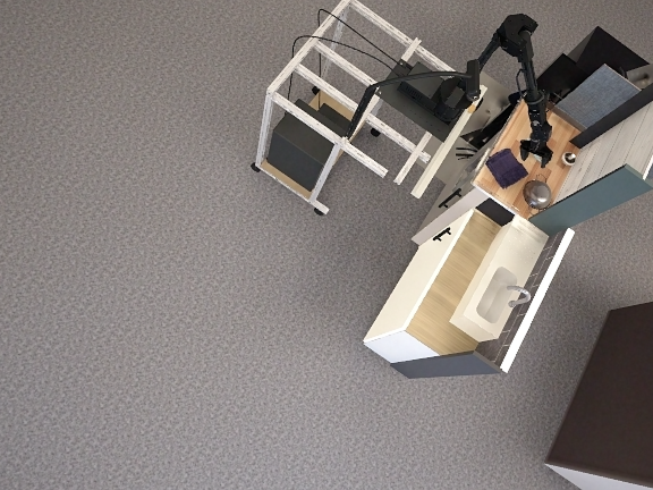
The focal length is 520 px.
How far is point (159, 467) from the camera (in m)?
1.726
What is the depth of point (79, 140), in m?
1.944
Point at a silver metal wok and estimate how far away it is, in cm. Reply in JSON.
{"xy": [535, 193], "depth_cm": 159.4}
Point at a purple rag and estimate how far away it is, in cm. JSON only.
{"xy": [506, 171], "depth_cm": 161.2}
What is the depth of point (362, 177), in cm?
217.2
